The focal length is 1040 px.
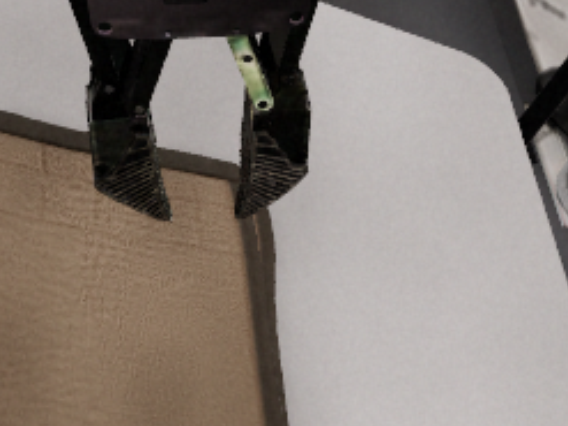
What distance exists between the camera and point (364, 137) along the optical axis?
0.709 m

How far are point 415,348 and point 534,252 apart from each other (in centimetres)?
15.5

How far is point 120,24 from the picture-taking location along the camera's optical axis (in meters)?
0.365

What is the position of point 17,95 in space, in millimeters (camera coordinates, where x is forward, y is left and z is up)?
(593, 152, 67)

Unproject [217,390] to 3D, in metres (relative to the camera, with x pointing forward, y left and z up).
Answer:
(0.511, 0.032, -0.086)

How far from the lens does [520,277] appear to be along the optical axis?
67.9 centimetres

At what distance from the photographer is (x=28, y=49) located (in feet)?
2.044

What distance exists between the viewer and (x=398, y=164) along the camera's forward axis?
2.312 feet

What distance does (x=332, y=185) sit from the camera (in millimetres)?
660

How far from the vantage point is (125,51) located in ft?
1.306

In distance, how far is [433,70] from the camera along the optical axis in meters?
0.807

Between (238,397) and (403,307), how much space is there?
5.54 inches

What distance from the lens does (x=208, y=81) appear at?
67.6cm

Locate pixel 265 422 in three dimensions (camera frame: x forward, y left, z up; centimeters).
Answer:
(51.0, 0.9, -10.2)
